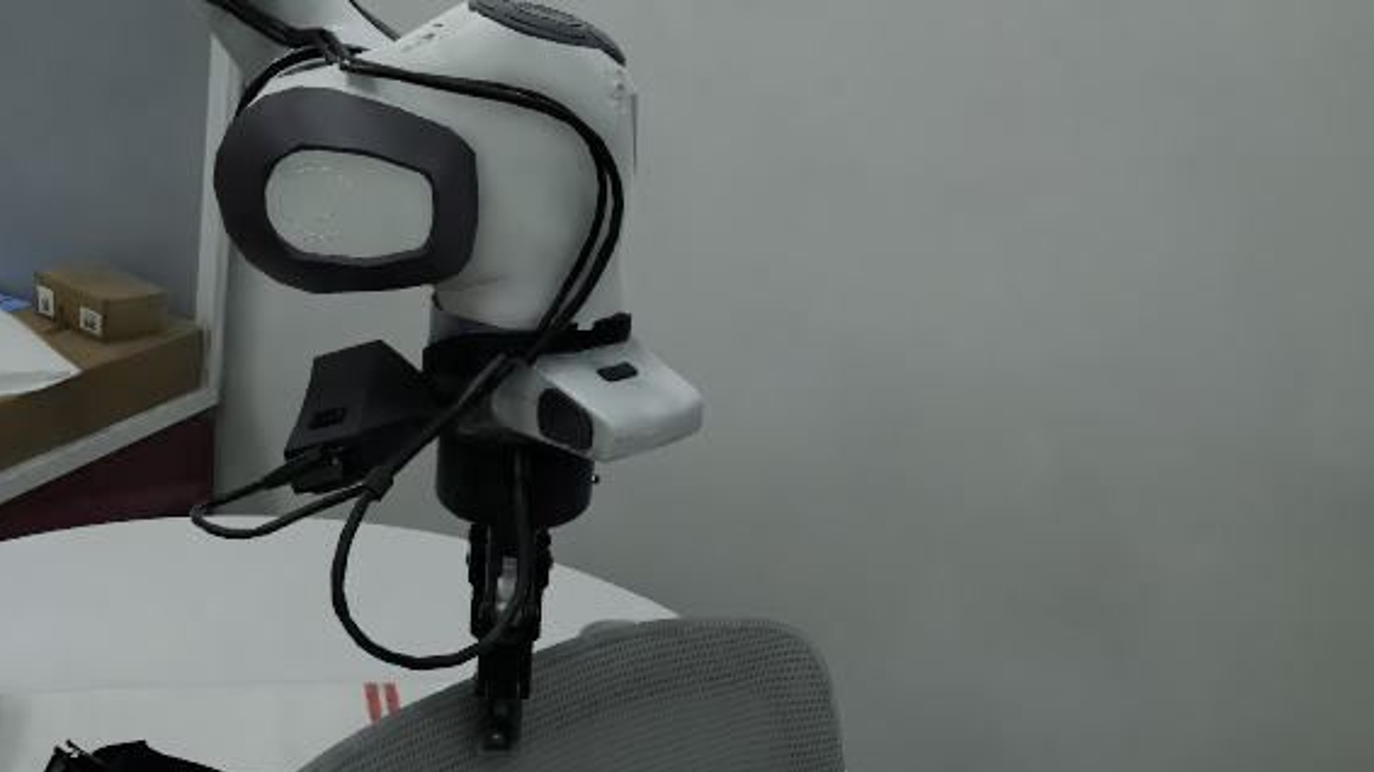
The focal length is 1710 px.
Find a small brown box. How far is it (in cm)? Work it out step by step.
Pixel: (95, 311)
Edge pixels: (34, 272), (164, 330)
Size in the image = sqrt((164 - 34)^2 + (330 - 272)^2) = 142 px
Real size: about 16.0 cm
Distance from the camera = focal length * real size / size in the image = 1710 * 16.0 / 142 = 192.7 cm
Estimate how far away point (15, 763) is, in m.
1.271
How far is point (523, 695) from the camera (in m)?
0.798
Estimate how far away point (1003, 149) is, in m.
1.722
